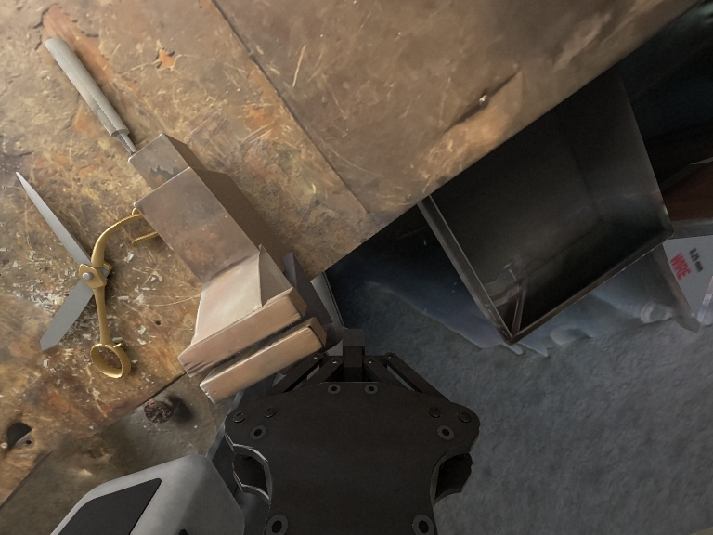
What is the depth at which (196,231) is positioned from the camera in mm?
253

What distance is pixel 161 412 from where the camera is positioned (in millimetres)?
1512

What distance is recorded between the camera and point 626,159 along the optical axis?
0.423 meters

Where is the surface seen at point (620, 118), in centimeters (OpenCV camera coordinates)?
(39.6, -22.3, 39.6)

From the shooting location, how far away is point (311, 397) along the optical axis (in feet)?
0.336

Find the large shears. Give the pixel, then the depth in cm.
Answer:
(75, 305), 33.5 cm

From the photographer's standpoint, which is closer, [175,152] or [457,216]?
[175,152]

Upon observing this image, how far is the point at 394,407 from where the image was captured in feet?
0.323

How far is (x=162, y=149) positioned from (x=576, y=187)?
65.8 centimetres

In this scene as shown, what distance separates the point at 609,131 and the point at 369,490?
0.597m

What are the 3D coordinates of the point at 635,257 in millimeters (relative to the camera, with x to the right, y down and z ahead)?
(467, -16, 442)

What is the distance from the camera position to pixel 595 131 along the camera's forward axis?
438 mm

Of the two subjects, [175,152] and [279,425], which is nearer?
[279,425]

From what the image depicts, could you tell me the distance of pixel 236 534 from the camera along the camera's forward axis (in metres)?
0.407

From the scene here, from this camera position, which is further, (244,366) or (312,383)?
(244,366)

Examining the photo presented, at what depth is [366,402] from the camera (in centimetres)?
10.0

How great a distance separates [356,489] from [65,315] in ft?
1.494

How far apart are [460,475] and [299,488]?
5.9 centimetres

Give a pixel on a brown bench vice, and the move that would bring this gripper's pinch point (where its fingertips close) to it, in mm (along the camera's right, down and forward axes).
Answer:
(239, 291), offset (-107, -20, 80)

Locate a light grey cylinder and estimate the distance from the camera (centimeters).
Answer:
(63, 53), 26.5 centimeters
